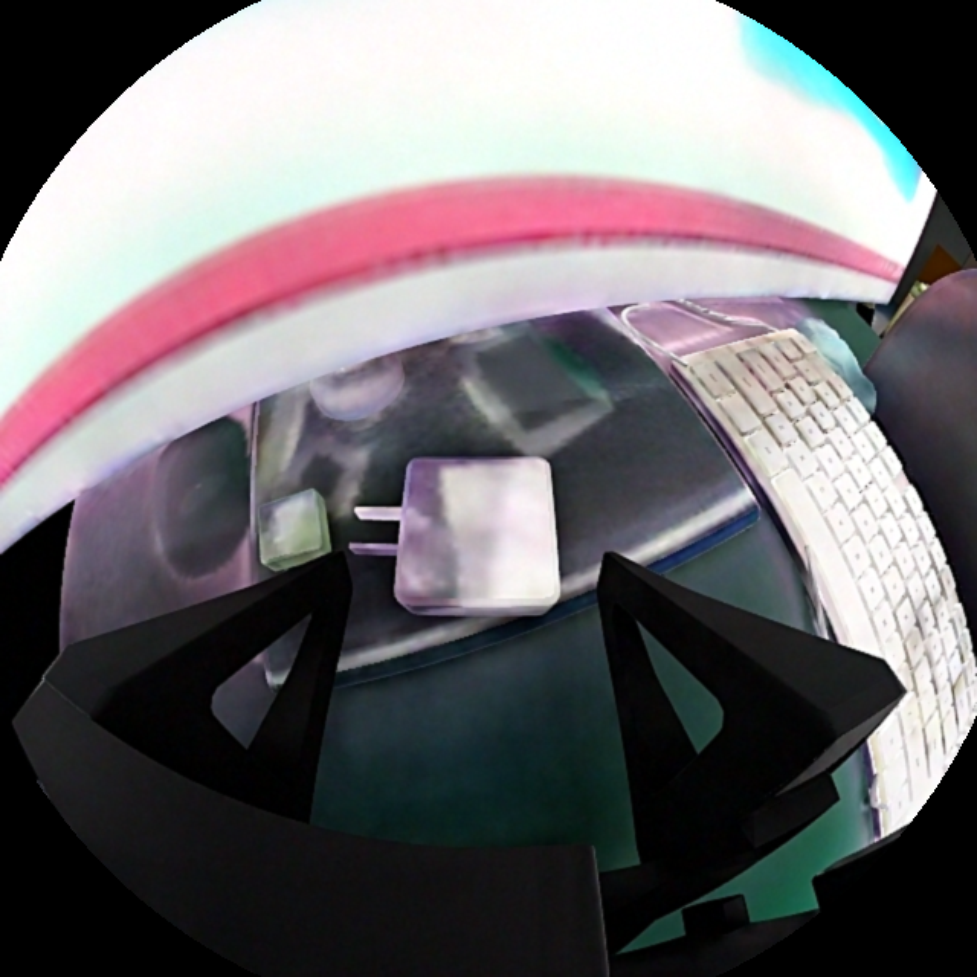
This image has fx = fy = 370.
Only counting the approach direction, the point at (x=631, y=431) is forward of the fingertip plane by 2.4 inches.
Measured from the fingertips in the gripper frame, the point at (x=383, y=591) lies 1.2 inches left, 0.6 inches down and 0.3 inches forward.
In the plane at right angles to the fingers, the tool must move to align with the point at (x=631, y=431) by 2.5 inches right and 0.9 inches up.
